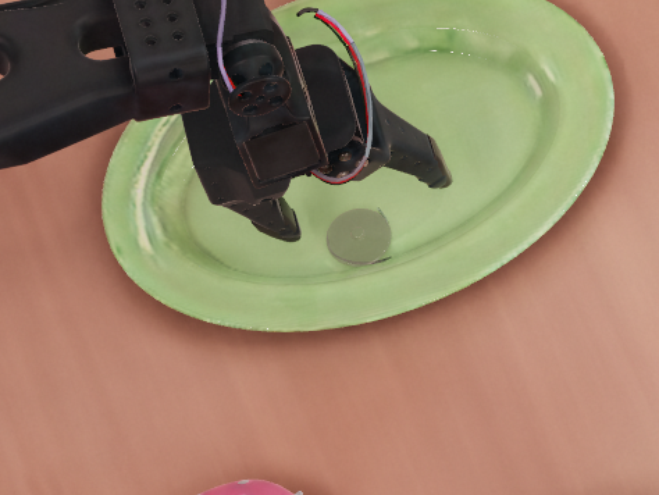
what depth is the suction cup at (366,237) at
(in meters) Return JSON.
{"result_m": 1.39}
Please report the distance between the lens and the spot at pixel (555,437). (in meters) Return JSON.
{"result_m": 1.35}
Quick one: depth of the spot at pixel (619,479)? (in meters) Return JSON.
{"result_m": 1.33}
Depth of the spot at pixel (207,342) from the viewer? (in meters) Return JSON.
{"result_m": 1.39}
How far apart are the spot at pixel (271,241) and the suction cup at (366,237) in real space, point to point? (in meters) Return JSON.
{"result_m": 0.04}
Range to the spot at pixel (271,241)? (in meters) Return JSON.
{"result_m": 1.40}
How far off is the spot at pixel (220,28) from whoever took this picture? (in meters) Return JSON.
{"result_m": 1.20}
